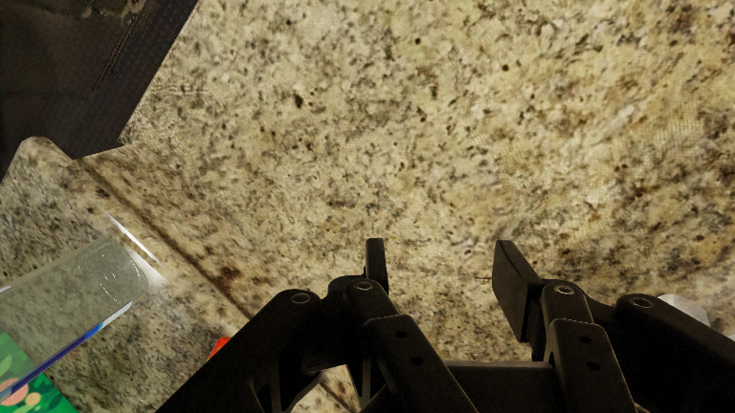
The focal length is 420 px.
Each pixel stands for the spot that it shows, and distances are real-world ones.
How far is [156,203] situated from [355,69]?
228 millimetres

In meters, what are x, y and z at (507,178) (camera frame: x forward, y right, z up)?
(0.370, 0.123, 0.025)

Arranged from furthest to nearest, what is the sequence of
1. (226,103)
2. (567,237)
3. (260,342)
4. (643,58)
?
(226,103), (567,237), (643,58), (260,342)

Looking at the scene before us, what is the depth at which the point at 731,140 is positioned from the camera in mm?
320

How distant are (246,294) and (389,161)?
0.618 ft

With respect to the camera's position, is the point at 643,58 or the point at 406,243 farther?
the point at 406,243

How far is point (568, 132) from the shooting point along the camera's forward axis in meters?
0.346

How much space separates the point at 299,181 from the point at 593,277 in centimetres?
29.0

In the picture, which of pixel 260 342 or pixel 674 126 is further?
pixel 674 126

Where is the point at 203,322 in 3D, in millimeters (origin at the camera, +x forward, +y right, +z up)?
(360, -140, -99)

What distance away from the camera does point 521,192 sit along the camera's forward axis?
0.372 metres

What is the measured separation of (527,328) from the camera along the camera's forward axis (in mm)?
134

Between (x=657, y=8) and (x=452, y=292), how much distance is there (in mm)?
286

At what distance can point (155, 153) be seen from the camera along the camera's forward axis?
451mm

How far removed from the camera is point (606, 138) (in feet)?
1.118

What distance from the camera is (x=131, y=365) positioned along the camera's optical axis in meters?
0.402

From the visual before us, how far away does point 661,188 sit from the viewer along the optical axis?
0.343 m
